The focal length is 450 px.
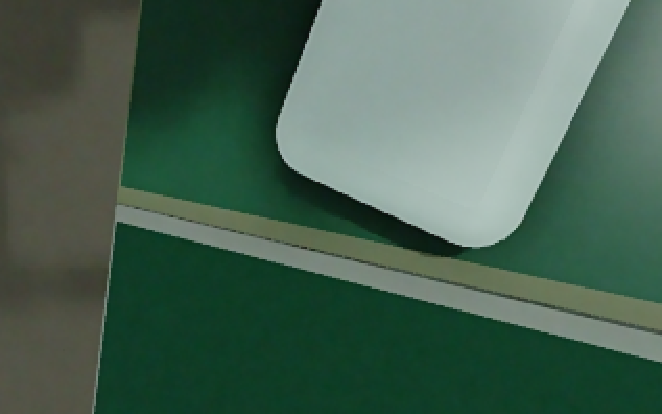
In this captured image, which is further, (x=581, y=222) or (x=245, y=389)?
(x=245, y=389)

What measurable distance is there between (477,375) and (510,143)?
75 millimetres

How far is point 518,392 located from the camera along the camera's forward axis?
13.6 cm

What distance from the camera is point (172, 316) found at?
0.179 m

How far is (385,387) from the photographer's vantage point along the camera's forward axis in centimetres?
15.0

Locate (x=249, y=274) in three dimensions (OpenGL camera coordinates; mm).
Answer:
(-30, -25, -166)

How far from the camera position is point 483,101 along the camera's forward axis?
107mm

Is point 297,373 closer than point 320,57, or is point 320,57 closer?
point 320,57

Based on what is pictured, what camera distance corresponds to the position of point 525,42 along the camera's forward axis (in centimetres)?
10.4

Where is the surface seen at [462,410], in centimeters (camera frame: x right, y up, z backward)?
(4.0, -6.3, -14.2)

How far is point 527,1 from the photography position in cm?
10.3

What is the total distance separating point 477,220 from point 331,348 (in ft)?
0.243

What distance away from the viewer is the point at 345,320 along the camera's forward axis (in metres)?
0.154

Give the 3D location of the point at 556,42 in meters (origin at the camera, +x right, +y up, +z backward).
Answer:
(0.049, 0.036, -0.101)

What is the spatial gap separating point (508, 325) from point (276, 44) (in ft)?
0.390

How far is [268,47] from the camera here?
0.161 metres

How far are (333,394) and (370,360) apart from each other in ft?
0.062

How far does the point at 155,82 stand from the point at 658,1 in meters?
0.165

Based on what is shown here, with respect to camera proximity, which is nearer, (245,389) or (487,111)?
(487,111)

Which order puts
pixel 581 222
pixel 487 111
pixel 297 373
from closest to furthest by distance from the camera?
pixel 487 111 → pixel 581 222 → pixel 297 373

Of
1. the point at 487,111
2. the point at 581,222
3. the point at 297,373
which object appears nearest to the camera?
the point at 487,111

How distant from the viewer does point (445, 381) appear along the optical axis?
14.3cm

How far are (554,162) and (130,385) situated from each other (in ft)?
0.590
